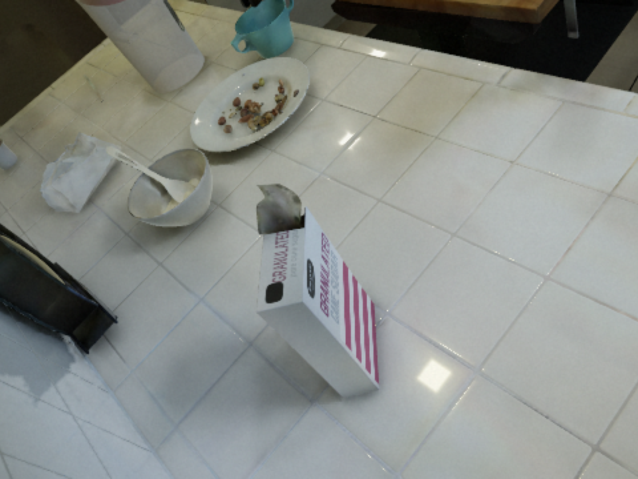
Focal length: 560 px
<question>Compute the depth of the white crumpled paper at x=72, y=166 in camera coordinates. Answer in centimeters. Tell me briefly.</question>
<answer>Maybe 94.8cm.</answer>
<question>Please report the distance between the lens and the granulated sugar box at x=319, y=312. Answer in centimeters. Tell me briefly.</question>
<answer>Estimated at 42.8cm.</answer>
<question>Looking at this photo, what's the depth of the teal cup at x=269, y=28? Answer in centimeters. Tell me briefly.</question>
<answer>92.9cm.</answer>
<question>Need depth of the point at x=637, y=144 from the camera. Answer in centimeters. Tell me briefly.</question>
<answer>Looks like 55.5cm.</answer>
<question>depth from camera for the translucent jug at x=158, y=43
Answer in centimeters. Tell me briefly.</question>
<answer>Around 99.7cm.</answer>
<question>For this image, determine the depth of the white plastic spoon at x=177, y=192. Answer in centimeters. Answer in a sentence.</question>
<answer>It's about 81.9cm away.</answer>
<question>Say the depth of the bowl at x=185, y=164. Answer in centimeters. Tell me briefly.</question>
<answer>82.2cm, roughly.</answer>
<question>what is distance of the point at x=613, y=128 to the camera
Answer in centimeters. Answer in a sentence.</question>
<answer>It's roughly 58.0cm from the lens.</answer>
